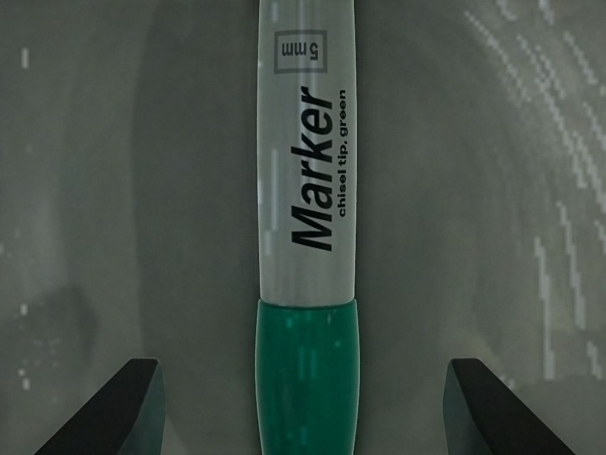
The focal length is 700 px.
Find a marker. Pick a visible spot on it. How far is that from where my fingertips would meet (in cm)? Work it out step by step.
Where the fingertips would meet: pixel (304, 385), depth ≈ 10.2 cm
Marker: pixel (295, 185), depth ≈ 13.6 cm
Ahead = object depth − fingertip depth = 13.6 − 10.2 = 3.4 cm
Right of the fingertips ≈ -0.2 cm
Down from the fingertips ≈ -3.1 cm
Distance = √(ahead² + right² + down²) = √(3.4² + (-0.2)² + (-3.1)²) = 4.6 cm
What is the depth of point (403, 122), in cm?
17.2
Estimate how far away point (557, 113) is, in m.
0.16
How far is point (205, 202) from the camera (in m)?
0.17
